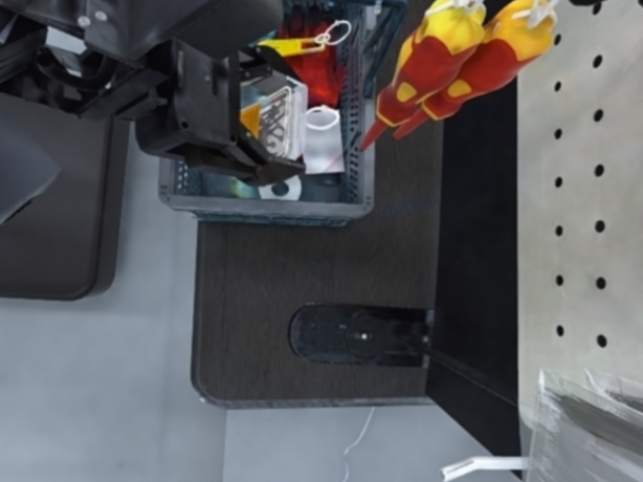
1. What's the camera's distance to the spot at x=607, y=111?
About 196 mm from the camera.
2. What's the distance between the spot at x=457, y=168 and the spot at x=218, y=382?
Approximately 410 mm.
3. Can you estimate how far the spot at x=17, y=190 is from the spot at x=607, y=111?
Close to 279 mm.
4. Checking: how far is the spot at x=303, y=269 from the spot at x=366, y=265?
Estimated: 86 mm.
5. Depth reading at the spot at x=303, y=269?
Maybe 512 mm.
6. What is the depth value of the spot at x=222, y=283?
Around 499 mm.
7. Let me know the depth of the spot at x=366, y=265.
The depth is 522 mm.
